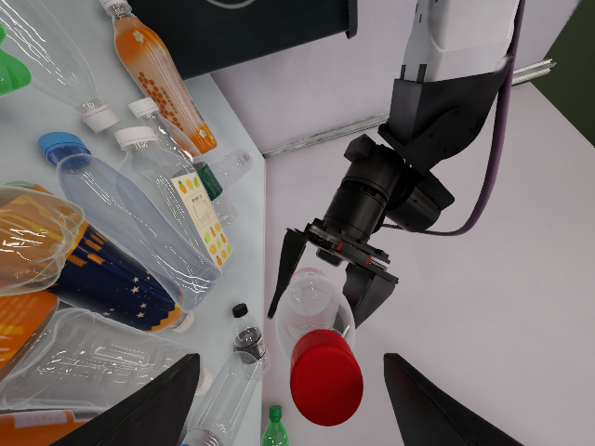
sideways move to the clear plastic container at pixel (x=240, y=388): 9.0 cm to the left
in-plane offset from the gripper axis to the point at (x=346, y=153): 5.9 cm to the right / 17.1 cm up
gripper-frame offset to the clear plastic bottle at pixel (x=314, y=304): 1.3 cm to the right / 2.6 cm up / 3.3 cm forward
